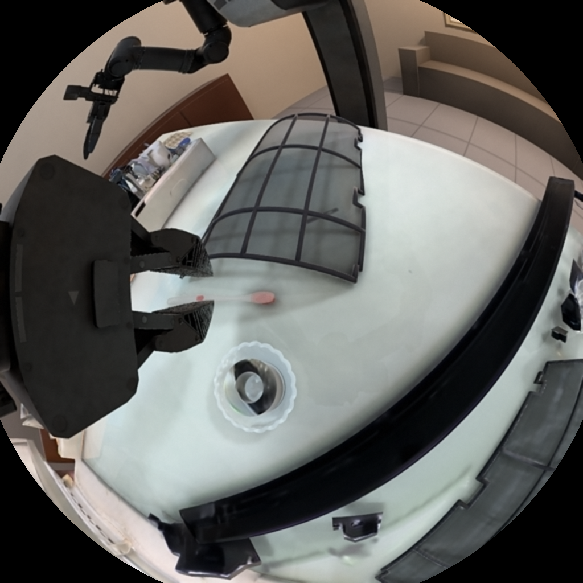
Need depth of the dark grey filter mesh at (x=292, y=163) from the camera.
0.240 m
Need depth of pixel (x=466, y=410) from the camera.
0.098 m
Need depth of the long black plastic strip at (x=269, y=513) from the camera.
0.119 m
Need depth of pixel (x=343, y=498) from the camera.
0.103 m
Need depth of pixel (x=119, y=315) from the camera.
0.060 m
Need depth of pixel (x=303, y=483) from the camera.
0.132 m
